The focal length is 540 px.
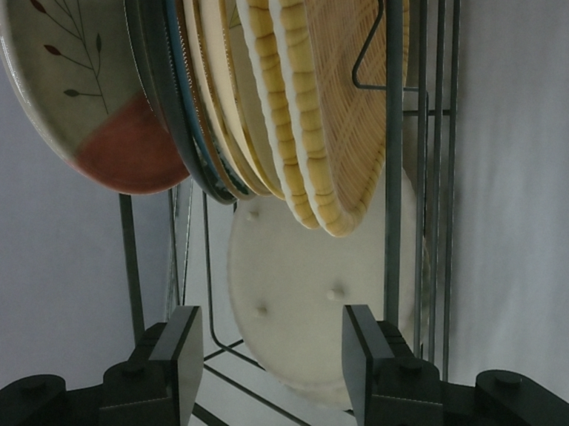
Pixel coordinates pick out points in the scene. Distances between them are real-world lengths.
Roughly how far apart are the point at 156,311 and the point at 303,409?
320 mm

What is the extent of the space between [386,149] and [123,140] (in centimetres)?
19.3

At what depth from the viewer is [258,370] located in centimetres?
52.5

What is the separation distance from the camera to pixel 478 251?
336 mm

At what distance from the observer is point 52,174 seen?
577 millimetres

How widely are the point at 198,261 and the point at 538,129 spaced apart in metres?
0.374

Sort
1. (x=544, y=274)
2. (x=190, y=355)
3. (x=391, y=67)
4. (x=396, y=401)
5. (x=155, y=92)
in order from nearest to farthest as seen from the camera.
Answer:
1. (x=396, y=401)
2. (x=190, y=355)
3. (x=391, y=67)
4. (x=155, y=92)
5. (x=544, y=274)

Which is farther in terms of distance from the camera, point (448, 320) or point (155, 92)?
point (448, 320)

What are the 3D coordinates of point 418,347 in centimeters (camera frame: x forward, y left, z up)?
(28.2, -7.0, -7.0)

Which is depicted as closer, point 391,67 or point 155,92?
point 391,67

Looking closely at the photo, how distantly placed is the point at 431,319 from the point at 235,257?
16.3 centimetres

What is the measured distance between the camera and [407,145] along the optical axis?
364mm

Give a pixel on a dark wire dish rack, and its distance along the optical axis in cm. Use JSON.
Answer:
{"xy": [397, 42], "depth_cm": 22.8}

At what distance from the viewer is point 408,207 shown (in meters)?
0.313

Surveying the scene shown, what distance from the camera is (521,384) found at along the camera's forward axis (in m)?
0.108

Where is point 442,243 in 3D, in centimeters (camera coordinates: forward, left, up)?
(35.4, -10.3, -2.0)

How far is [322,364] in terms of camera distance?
1.111 ft

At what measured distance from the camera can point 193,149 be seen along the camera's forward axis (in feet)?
0.859
